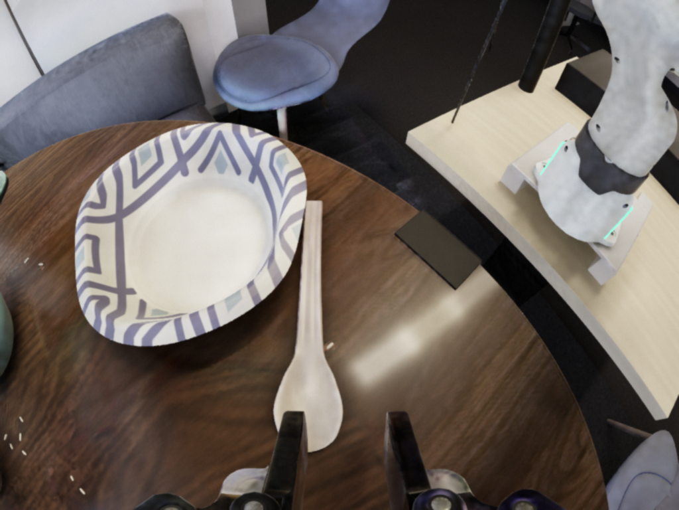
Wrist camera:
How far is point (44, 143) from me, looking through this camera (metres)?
It's about 0.962 m away.

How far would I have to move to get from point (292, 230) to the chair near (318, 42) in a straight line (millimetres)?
Roughly 1624 mm in a straight line.

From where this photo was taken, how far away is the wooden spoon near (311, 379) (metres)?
Depth: 0.167 m.

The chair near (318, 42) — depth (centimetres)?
Roughly 144.6 cm.

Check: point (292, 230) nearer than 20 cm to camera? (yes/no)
Yes.

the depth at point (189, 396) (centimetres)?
The depth is 16.3 cm.

